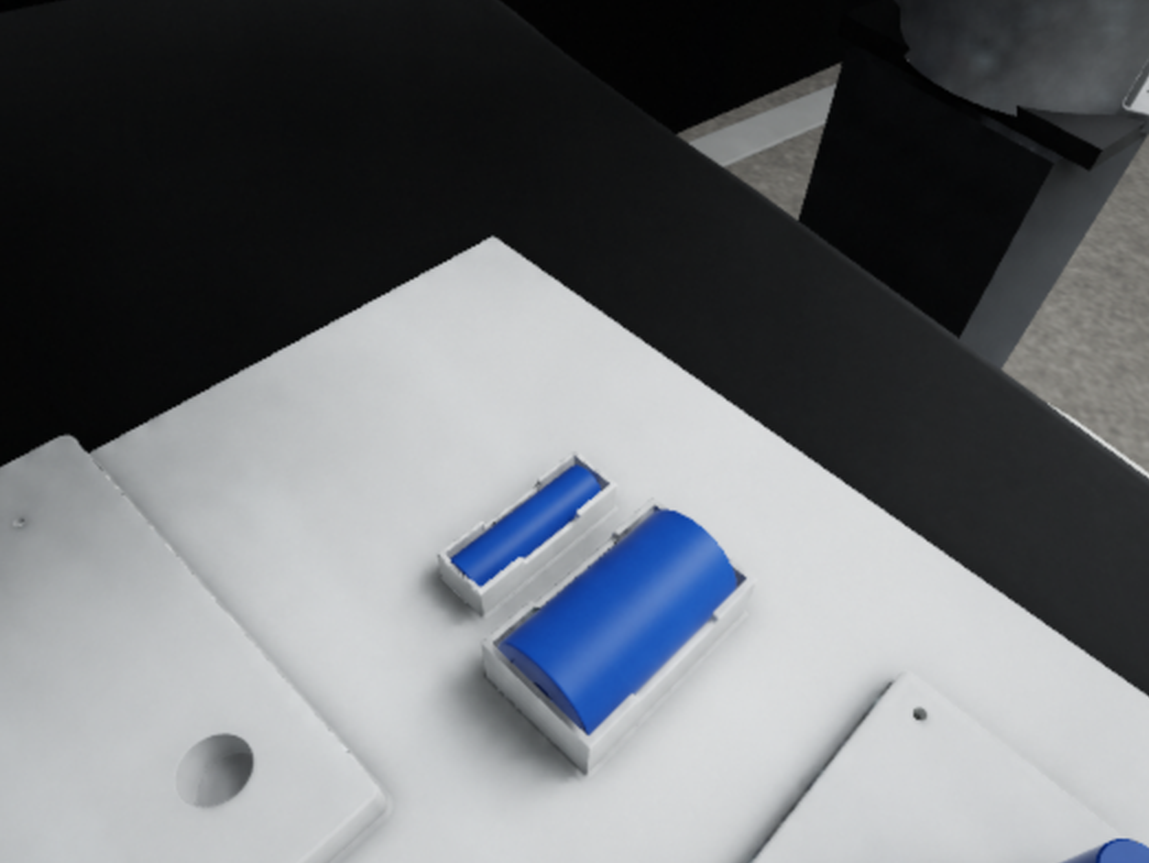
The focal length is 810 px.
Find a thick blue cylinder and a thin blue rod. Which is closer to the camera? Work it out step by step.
Thick blue cylinder: at (606, 626), depth ≈ 19.5 cm
Thin blue rod: at (520, 525), depth ≈ 23.1 cm
Compare the depths: 19.5 < 23.1
Answer: thick blue cylinder
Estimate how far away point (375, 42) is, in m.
0.43
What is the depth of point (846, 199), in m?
0.52
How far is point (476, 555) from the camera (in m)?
0.22
